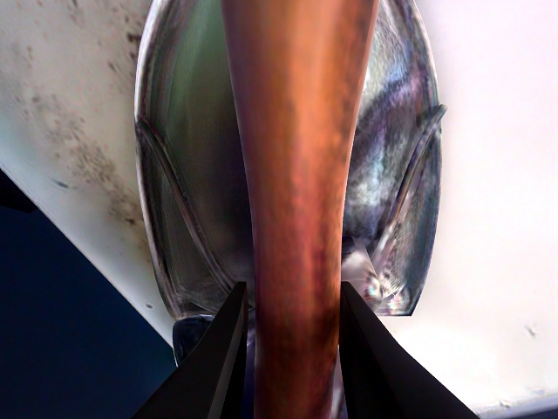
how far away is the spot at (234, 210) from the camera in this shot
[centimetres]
Approximately 17.1 centimetres
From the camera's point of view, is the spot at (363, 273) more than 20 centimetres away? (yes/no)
No
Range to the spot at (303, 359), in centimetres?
Approximately 9.6 centimetres
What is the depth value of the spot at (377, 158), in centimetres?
Approximately 16.4 centimetres
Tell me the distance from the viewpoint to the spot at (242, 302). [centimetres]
Approximately 9.8 centimetres
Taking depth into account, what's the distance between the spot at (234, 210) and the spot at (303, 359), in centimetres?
Approximately 9.0 centimetres
